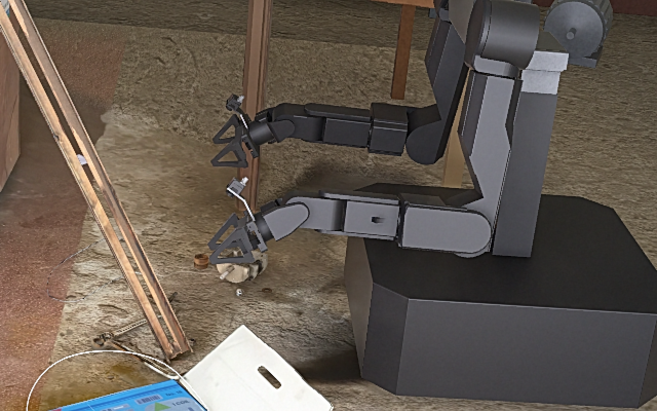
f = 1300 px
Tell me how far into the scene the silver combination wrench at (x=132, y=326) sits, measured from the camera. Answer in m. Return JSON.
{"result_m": 2.75}

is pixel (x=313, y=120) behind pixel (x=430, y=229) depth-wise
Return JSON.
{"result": true}

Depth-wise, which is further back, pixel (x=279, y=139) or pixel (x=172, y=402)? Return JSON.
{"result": "pixel (x=279, y=139)"}

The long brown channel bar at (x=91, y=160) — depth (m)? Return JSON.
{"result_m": 2.51}

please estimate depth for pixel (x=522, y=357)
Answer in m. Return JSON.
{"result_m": 2.50}

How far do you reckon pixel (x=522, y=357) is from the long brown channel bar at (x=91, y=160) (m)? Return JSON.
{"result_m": 0.91}

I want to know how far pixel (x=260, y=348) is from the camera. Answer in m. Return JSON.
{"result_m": 2.31}

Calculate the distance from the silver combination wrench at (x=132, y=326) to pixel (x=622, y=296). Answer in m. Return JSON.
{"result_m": 1.01}

